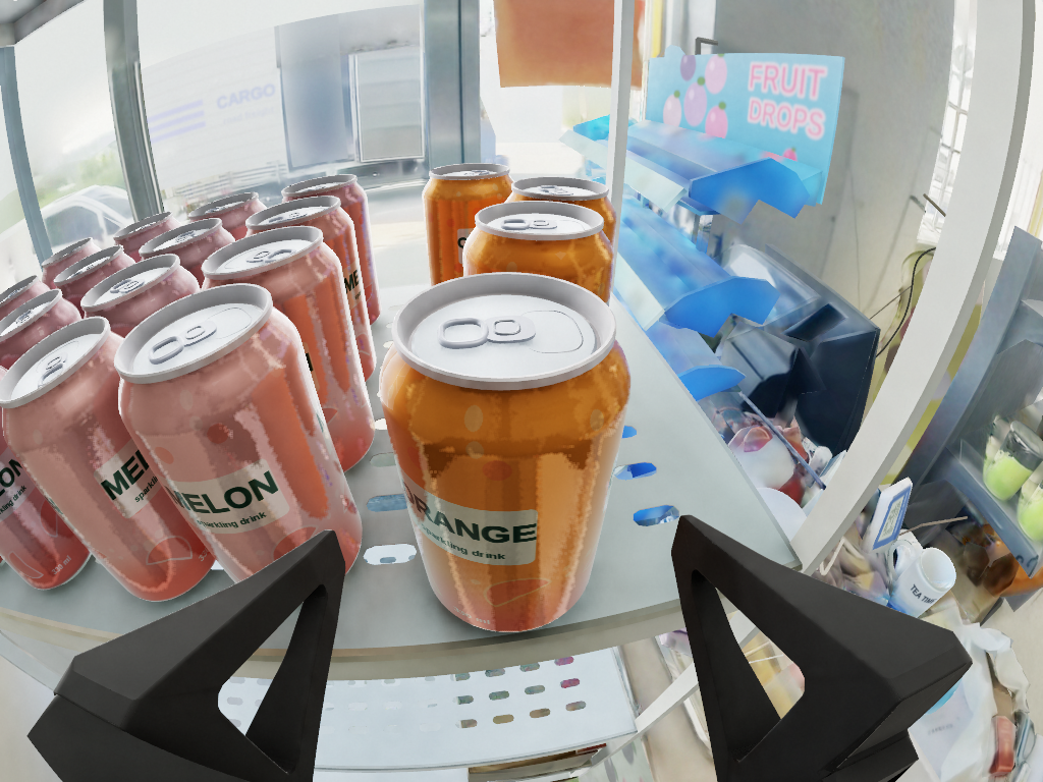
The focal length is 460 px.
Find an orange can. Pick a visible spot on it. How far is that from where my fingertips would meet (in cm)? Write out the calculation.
Where the fingertips would meet: pixel (505, 547), depth ≈ 11.2 cm
Orange can: pixel (494, 422), depth ≈ 9.0 cm
Ahead = object depth − fingertip depth = 9.0 − 11.2 = -2.2 cm
Right of the fingertips ≈ -0.1 cm
Down from the fingertips ≈ -3.4 cm
Total distance = √(ahead² + right² + down²) = √((-2.2)² + (-0.1)² + (-3.4)²) = 4.1 cm
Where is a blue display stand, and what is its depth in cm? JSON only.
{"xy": [704, 138], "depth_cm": 54.0}
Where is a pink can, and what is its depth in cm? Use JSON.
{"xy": [257, 435], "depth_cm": 10.9}
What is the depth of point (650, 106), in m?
0.701
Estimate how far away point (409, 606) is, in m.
0.161
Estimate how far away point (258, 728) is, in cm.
7.2
